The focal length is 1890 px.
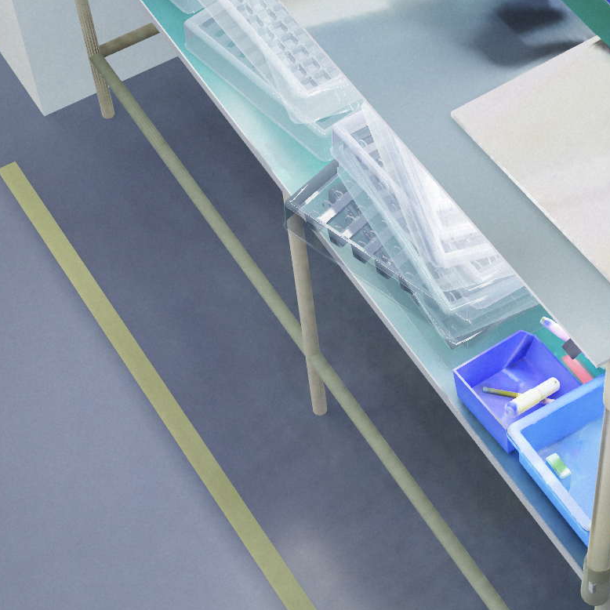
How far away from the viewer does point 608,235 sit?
6.748ft

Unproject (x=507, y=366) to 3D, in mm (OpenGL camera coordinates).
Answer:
(273, -83, -2537)

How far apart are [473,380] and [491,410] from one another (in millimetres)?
48

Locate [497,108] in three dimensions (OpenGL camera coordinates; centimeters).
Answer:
(22.3, 22.8, -218.5)

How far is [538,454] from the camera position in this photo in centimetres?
244.8

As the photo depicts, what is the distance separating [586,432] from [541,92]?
19.78 inches

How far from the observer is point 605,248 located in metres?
2.046

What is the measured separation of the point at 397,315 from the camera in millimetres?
2608

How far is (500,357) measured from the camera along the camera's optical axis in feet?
8.242

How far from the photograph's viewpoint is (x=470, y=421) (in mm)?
2492

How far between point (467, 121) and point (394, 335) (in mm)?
502

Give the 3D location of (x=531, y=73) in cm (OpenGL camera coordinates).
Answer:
(26.7, 27.2, -221.5)

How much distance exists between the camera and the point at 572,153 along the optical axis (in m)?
2.134

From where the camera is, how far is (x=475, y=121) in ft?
7.135

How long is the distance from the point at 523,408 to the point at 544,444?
5.8 centimetres

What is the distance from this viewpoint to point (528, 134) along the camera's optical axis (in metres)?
2.156
